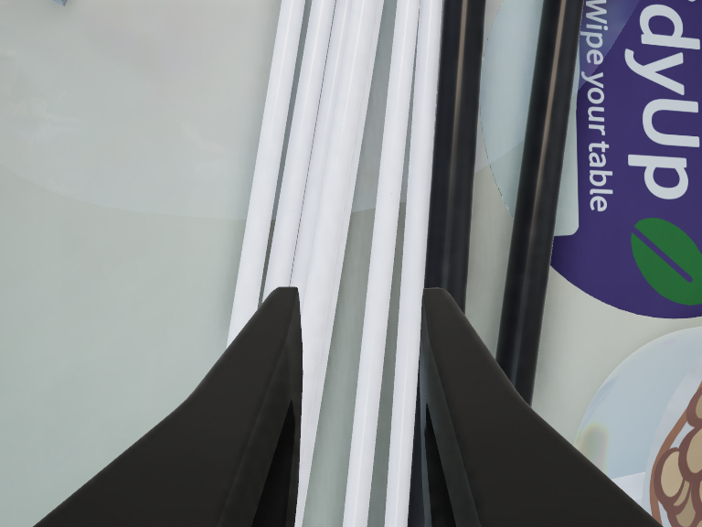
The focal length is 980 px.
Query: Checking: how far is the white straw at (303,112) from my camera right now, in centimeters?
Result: approx. 24.8 centimeters
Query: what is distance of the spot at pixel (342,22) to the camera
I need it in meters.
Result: approx. 0.253 meters
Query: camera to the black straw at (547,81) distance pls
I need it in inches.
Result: approx. 10.4 inches
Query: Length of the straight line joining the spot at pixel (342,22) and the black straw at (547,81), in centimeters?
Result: approx. 5.8 centimeters
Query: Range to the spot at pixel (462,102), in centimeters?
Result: approx. 25.4 centimeters
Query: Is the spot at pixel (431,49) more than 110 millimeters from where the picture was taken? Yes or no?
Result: yes
